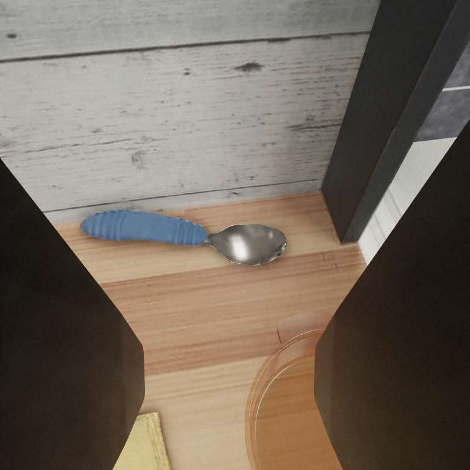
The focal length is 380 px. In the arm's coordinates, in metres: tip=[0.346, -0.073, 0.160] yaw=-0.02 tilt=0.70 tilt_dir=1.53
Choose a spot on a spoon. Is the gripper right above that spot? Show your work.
Spoon: pixel (260, 252)
Spot straight below the gripper: (230, 427)
Error right in the picture ≈ 0.020 m
Error up in the picture ≈ 0.101 m
Picture right, in the arm's axes = (cos(yaw), sin(yaw)) = (cos(-0.02), sin(-0.02)) = (1.000, -0.020)
Picture up, in the arm's axes = (-sin(yaw), cos(yaw)) = (0.020, 1.000)
Move = error right × picture right + error up × picture up = 0.020 × (1.000, -0.020) + 0.101 × (0.020, 1.000) = (0.022, 0.101) m
Goal = tip + move = (0.346, -0.073) + (0.022, 0.101) = (0.368, 0.028) m
Length of the move = √(0.022² + 0.101²) = 0.103 m
Lined up (within 0.02 m)? 0.103 ≥ 0.02, so no
